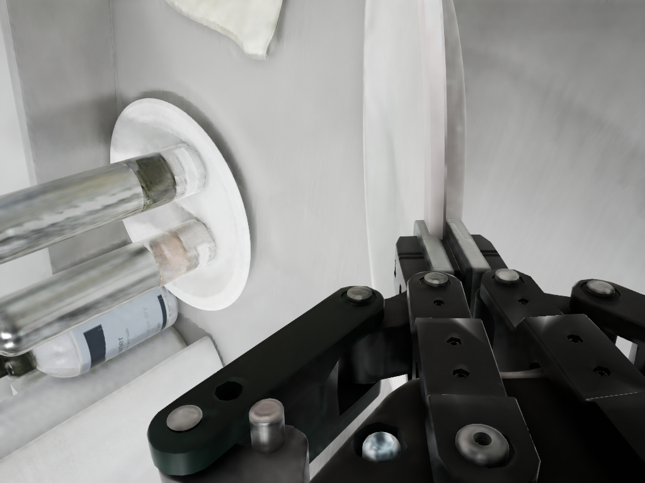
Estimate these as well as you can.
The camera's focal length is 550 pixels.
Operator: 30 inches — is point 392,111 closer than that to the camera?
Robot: yes
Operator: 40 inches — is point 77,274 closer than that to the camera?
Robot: yes
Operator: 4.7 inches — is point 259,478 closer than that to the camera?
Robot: yes
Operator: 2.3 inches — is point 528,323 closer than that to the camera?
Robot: no
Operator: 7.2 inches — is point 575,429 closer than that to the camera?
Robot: yes
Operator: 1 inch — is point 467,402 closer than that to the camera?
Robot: no
